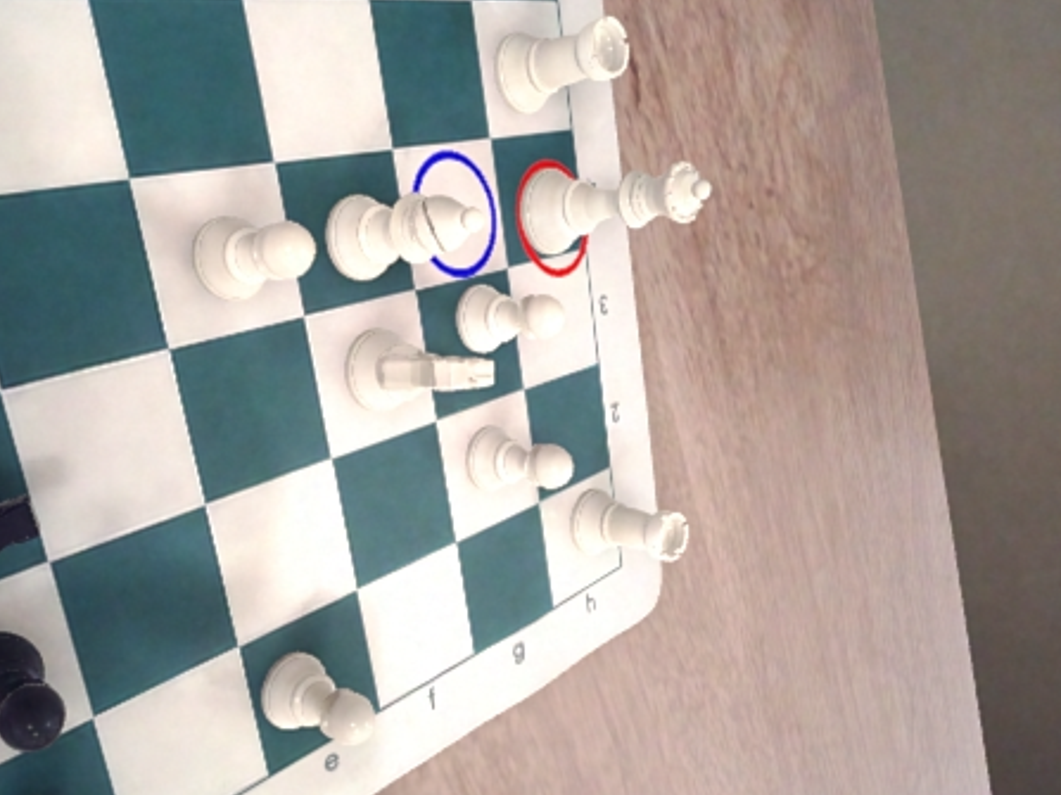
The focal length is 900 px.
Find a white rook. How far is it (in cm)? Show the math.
Location: (535, 67)
Opposite edges: (496, 83), (624, 28)
Size in pixels = sqrt((624 - 496)**2 + (83 - 28)**2) = 139 px
Physical size ~ 3.8 cm
Depth = focal length * physical size / size in pixels = 900 * 3.8 / 139 = 24.6 cm
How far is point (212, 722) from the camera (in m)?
0.223
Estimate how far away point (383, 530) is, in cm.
25.3
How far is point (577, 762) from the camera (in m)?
0.326
